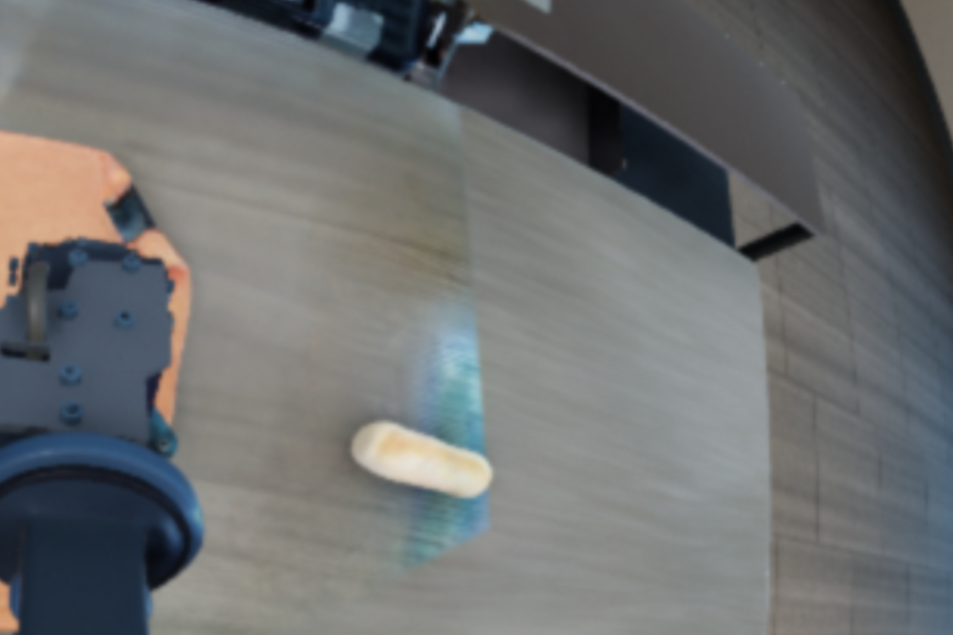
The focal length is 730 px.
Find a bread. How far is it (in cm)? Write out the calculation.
Position in the image: (431, 456)
Edges: (355, 438), (487, 485)
Size in pixels = √((487 − 355)² + (485 − 438)²) = 140 px
Physical size ≈ 9.0 cm
Depth = focal length × physical size ÷ size in pixels = 730 × 9.0 ÷ 140 = 46.9 cm
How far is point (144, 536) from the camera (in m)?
0.129
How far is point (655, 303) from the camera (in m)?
0.628
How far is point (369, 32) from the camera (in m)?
0.492
